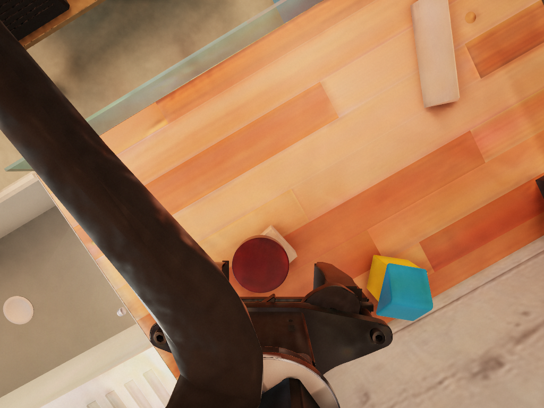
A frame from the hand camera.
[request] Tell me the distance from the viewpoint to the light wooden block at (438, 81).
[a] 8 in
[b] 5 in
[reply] [a] 8 in
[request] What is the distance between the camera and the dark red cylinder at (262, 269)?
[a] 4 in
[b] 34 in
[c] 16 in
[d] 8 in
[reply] [d] 8 in
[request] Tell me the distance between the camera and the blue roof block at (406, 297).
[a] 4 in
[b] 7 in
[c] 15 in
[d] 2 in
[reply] [b] 7 in
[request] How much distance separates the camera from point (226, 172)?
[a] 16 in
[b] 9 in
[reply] [b] 9 in
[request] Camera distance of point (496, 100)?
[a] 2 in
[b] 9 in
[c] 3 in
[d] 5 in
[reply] [b] 9 in
